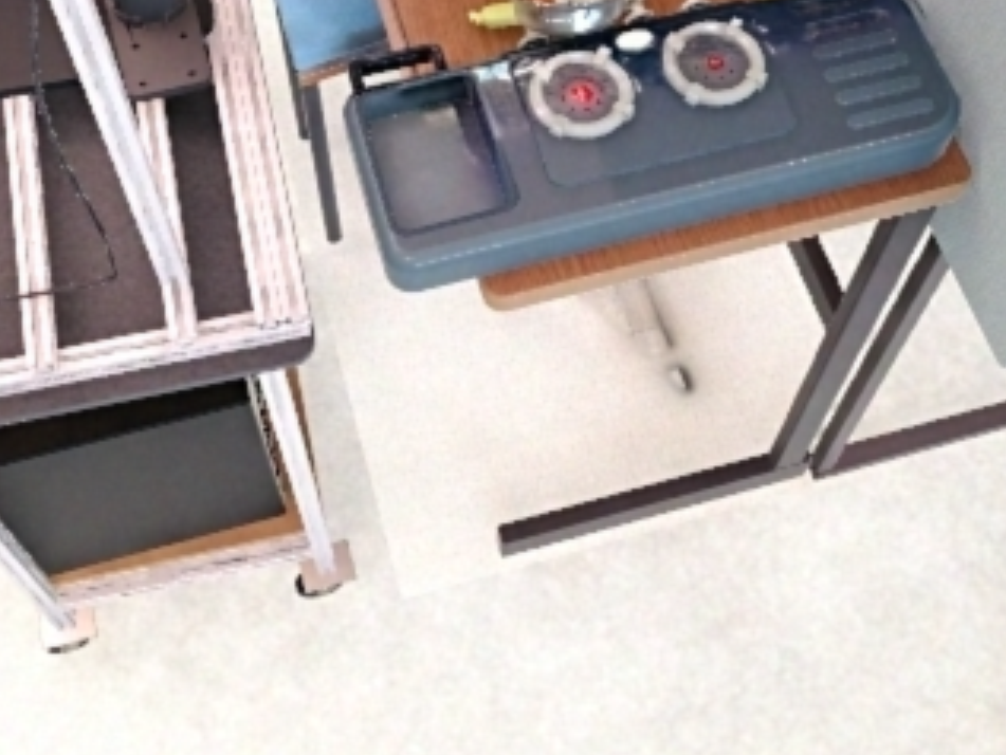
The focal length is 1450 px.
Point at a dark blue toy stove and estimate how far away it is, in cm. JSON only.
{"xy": [801, 131], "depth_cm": 112.1}
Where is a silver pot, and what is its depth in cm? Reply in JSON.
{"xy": [560, 14], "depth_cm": 114.0}
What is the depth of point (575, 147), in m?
1.109
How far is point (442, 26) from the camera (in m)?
1.225
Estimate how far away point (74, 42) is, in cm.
84.3
